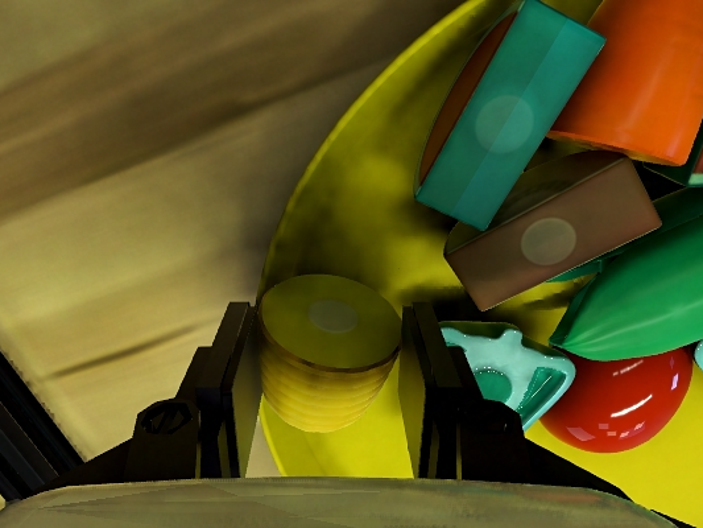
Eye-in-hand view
What's the distance from my viewpoint to the surface at 627,127, in millimeters? Format: JSON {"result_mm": 116}
Not the pixel distance, the real one: how far is the surface at 206,122 from the brown toy food block near 603,203, in millimeters? Format: JSON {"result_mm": 112}
what is distance between the surface at 111,75 and the surface at 307,221
(in millimeters) Format: JSON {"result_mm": 71}
